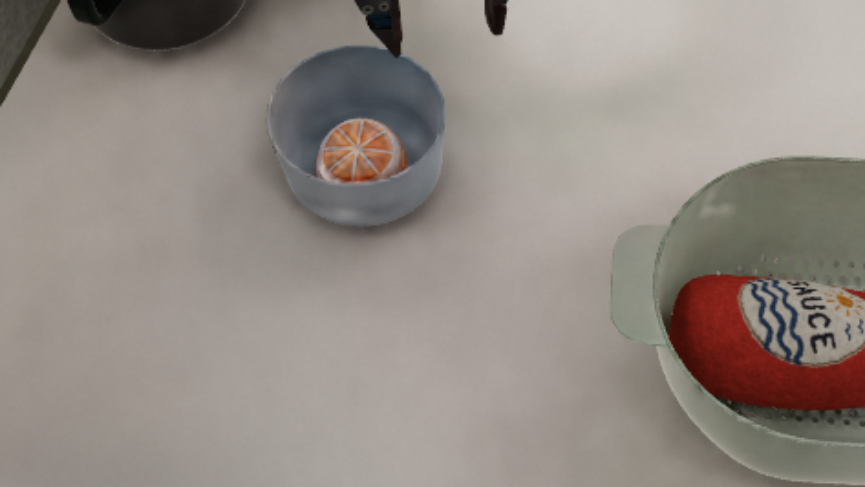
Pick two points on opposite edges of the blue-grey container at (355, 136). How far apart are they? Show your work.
True span ~ 11.7 cm
Edges: (355, 45), (355, 224)
Span in pixels = 224 - 45 = 179 px
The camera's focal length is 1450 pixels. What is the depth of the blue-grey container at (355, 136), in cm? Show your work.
Depth = focal length * true span / span in pixels = 1450 * 11.7 / 179 = 94.8 cm
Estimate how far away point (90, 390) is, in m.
0.86
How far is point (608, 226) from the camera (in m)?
0.93
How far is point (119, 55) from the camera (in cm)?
101.1
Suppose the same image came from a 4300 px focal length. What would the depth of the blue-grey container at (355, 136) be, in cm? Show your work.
Depth = focal length * true span / span in pixels = 4300 * 11.7 / 179 = 281.1 cm
